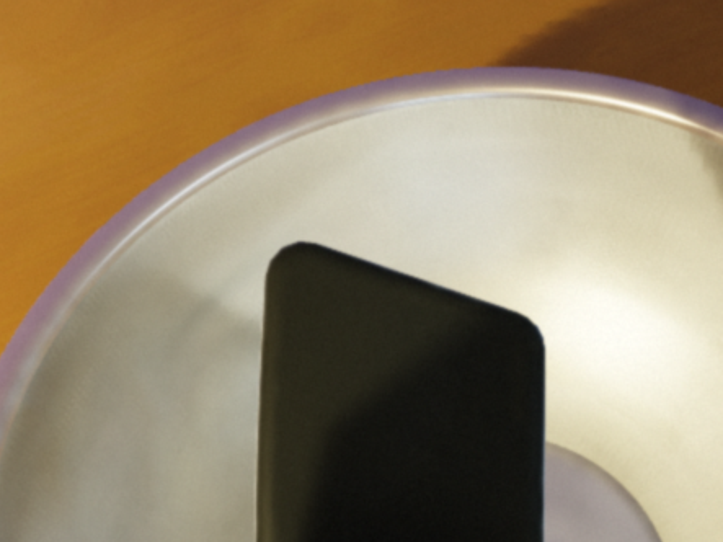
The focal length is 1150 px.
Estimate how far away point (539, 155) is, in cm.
27.2
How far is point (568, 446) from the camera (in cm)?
28.8
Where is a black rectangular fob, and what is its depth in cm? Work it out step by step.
Pixel: (423, 539)
Edges: (255, 506), (545, 506)
Size in the image = 545 − 255 = 290 px
True size ≈ 3.6 cm
Depth = focal length × true size ÷ size in the image = 1150 × 3.6 ÷ 290 = 14.3 cm
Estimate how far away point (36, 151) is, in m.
0.369
